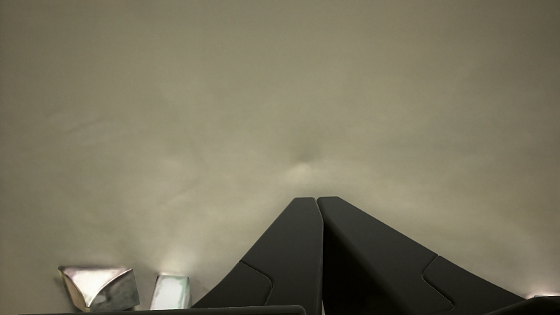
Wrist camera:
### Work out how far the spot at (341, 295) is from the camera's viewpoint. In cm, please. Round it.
I'd estimate 9 cm.

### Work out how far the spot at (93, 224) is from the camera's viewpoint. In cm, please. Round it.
I'd estimate 13 cm.

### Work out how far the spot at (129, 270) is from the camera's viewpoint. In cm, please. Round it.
I'd estimate 14 cm.

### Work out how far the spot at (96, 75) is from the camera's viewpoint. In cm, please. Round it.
I'd estimate 11 cm.

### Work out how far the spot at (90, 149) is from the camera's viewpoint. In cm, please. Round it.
I'd estimate 12 cm.

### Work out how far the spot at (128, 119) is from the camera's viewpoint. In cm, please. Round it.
I'd estimate 11 cm.

